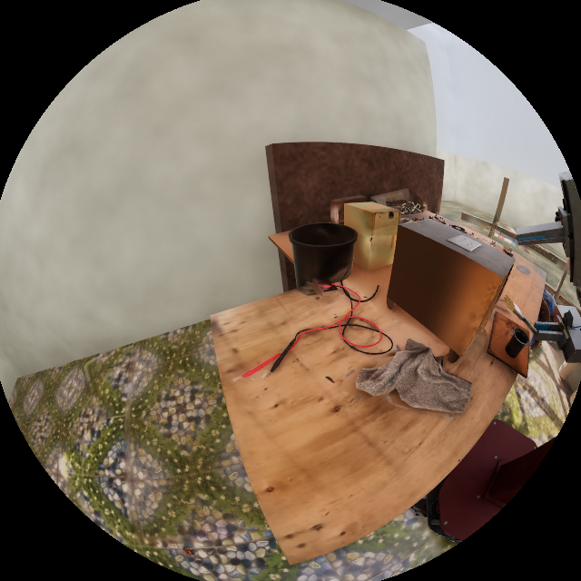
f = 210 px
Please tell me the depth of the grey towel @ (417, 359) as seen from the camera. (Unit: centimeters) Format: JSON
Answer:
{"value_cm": 35}
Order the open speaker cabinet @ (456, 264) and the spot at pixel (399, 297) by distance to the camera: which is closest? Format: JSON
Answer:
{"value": "open speaker cabinet @ (456, 264)"}
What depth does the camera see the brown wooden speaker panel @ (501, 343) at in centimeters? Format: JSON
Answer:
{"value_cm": 34}
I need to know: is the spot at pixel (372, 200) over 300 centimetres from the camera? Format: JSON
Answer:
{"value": false}
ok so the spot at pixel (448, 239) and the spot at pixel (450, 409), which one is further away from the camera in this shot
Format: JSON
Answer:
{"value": "spot at pixel (448, 239)"}
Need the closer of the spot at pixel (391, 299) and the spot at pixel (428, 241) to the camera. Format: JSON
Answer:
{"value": "spot at pixel (428, 241)"}
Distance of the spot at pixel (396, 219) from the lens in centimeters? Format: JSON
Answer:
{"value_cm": 63}
